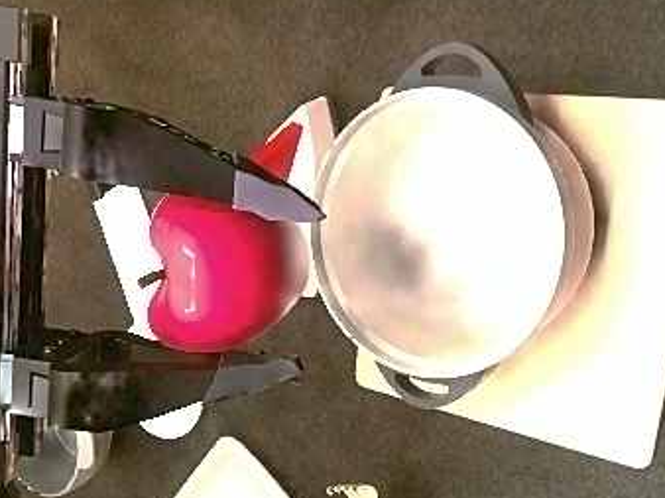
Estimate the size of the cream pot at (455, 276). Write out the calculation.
Real span ≈ 11.8 cm
Opposite edges: (336, 320), (552, 129)
Span in the image = √((552 - 336)² + (320 - 129)²) = 288 px
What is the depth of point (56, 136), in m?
0.250
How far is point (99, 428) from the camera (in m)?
0.268
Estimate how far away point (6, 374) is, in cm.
27.3
